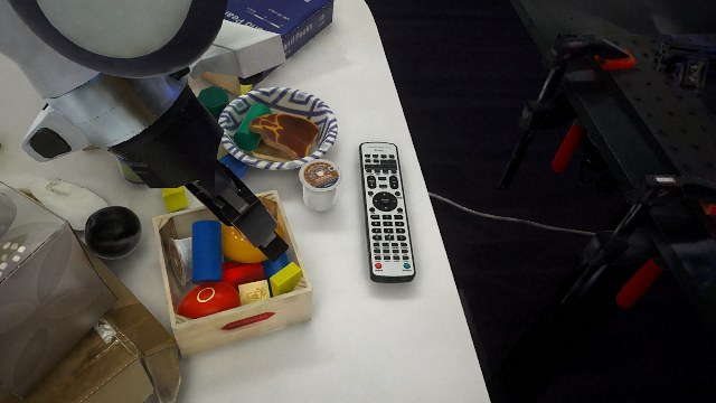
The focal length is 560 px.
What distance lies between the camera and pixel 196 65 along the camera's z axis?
408 mm

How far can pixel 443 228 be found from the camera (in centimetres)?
163.0

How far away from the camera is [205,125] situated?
42.1 centimetres

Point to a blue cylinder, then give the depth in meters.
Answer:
(205, 260), 0.547 meters

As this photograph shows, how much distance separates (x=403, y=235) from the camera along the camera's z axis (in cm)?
63.5

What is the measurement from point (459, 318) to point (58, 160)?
0.514 metres

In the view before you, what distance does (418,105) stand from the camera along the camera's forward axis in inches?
77.51

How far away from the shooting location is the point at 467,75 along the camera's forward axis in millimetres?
2105

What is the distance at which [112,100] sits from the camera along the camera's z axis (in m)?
0.359

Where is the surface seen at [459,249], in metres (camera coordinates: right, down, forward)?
(0.287, 0.135, 1.589)

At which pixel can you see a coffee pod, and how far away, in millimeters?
[323,179], 647 millimeters

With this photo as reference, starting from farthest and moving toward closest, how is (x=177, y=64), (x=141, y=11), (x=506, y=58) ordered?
1. (x=506, y=58)
2. (x=177, y=64)
3. (x=141, y=11)

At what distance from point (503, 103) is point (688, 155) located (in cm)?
150.5

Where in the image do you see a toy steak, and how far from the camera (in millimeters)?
(294, 131), 716 millimeters

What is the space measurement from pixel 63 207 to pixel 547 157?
156.7cm

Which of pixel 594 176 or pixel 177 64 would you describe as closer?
pixel 177 64

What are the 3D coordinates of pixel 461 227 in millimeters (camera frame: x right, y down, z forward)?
(303, 77, 1639)

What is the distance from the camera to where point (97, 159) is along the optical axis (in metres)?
0.694

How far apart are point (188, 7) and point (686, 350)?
158.8cm

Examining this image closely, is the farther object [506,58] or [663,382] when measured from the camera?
[506,58]
